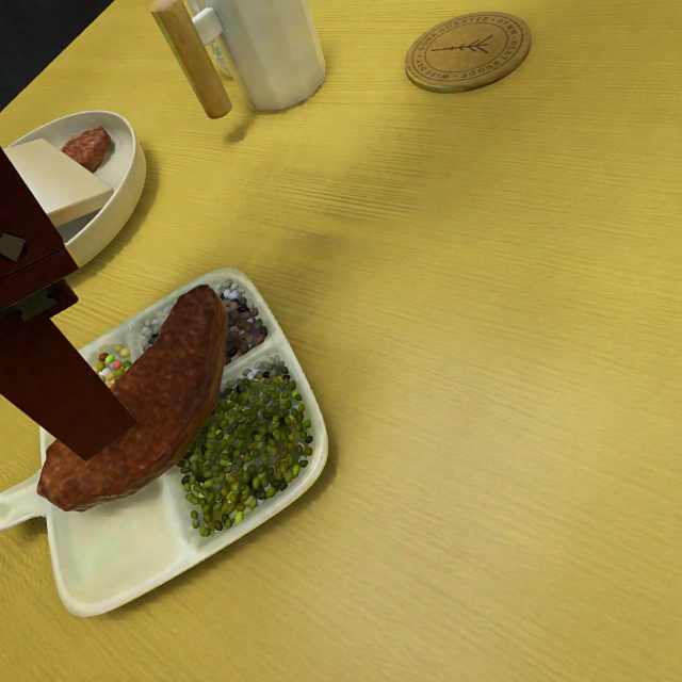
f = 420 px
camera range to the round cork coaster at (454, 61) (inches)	13.1
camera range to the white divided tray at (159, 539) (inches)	8.7
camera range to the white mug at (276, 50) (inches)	13.2
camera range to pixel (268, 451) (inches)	8.6
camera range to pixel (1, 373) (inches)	4.6
